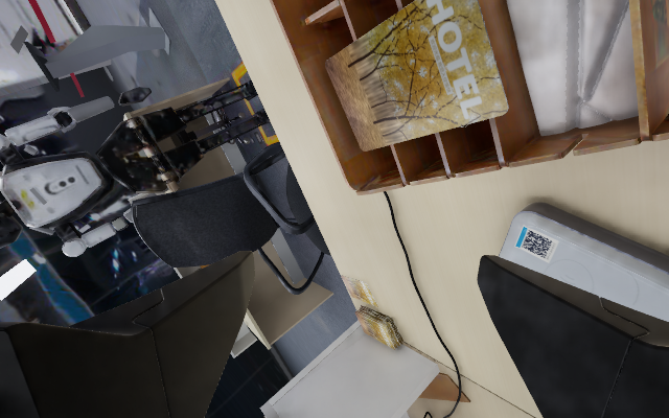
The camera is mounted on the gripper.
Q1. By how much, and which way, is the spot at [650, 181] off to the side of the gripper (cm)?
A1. Right 18 cm

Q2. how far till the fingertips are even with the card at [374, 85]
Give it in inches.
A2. 3 in

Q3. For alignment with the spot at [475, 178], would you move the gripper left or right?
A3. Right

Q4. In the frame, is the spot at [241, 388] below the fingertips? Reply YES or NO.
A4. YES

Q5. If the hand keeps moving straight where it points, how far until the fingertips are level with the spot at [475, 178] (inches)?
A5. 7 in

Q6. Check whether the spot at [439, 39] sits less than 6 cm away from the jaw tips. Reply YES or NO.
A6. NO

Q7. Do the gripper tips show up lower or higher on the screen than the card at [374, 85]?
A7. Lower

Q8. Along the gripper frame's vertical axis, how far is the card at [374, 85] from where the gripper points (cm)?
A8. Up 6 cm

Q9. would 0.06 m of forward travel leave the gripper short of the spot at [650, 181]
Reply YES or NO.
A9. YES

